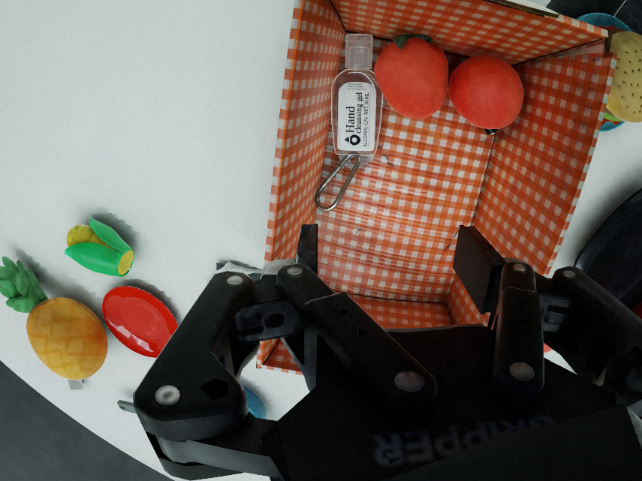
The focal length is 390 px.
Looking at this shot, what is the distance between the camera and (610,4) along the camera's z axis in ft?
0.72

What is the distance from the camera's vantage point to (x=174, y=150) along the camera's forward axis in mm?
312

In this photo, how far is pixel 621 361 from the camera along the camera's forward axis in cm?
7.8

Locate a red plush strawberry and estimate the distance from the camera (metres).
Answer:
[409,86], 0.224 metres

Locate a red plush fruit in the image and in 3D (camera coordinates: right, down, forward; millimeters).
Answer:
[475, 96], at (94, -86, 214)

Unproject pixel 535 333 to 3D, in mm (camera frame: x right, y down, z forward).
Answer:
(52, 24, 85)

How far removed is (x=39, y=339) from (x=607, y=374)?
1.506 feet

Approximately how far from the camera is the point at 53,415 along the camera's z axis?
35.09 inches

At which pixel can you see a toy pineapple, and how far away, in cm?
(69, 325), 35.5 cm

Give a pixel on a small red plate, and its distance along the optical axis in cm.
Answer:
[128, 307], 39.4 cm

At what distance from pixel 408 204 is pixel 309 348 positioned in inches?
8.64

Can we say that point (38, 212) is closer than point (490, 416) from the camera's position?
No

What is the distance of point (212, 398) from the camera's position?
8.0 cm

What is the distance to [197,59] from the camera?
0.28 metres

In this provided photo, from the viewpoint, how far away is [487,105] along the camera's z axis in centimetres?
21.5

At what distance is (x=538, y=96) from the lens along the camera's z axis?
8.72 inches

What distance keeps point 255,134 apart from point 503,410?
27.3 cm

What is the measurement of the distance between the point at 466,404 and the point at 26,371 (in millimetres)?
689

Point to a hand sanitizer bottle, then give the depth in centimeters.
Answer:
(357, 119), 26.2 centimeters

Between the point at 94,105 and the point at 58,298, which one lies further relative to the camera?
the point at 58,298

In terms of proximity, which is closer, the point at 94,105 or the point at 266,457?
the point at 266,457

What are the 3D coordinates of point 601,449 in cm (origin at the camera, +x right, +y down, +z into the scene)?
(3.4, 2.7, 3.6)
